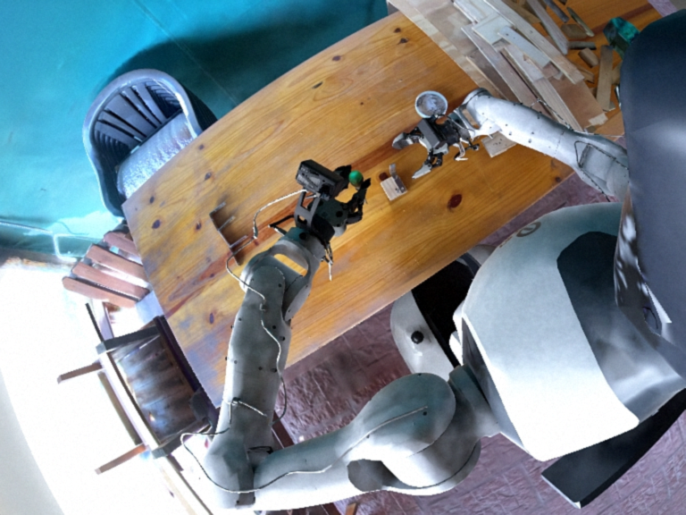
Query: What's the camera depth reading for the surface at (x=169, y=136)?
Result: About 107.8 cm
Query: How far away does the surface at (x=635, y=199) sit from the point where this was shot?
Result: About 11.2 cm
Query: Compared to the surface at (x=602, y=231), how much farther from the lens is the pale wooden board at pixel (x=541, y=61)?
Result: About 45.9 cm
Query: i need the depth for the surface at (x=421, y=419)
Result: About 29.8 cm
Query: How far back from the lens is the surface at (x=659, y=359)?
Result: About 15.8 cm
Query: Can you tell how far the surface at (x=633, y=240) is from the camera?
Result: About 13.4 cm
